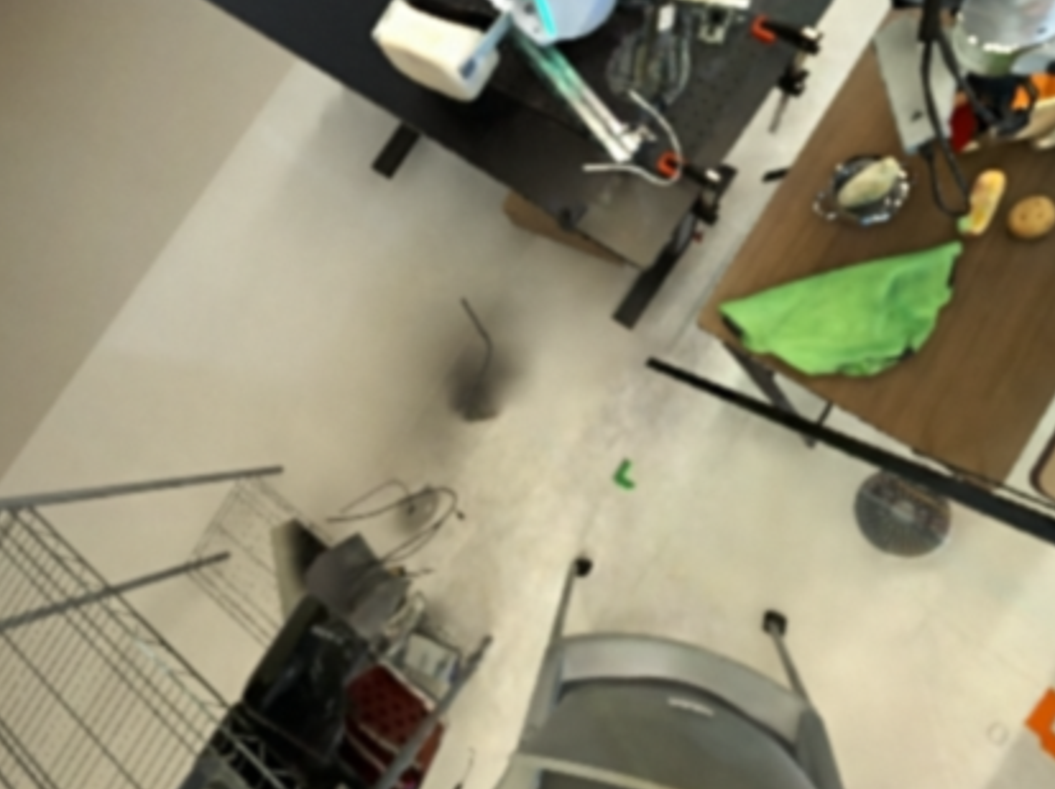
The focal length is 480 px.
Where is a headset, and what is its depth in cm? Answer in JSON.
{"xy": [420, 31], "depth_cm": 70.0}
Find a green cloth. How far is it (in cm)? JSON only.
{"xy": [813, 310], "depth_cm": 70.6}
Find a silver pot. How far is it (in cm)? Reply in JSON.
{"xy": [844, 177], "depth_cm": 72.8}
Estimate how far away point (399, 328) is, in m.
1.61
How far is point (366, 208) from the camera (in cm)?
171.1
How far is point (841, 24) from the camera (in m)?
1.50
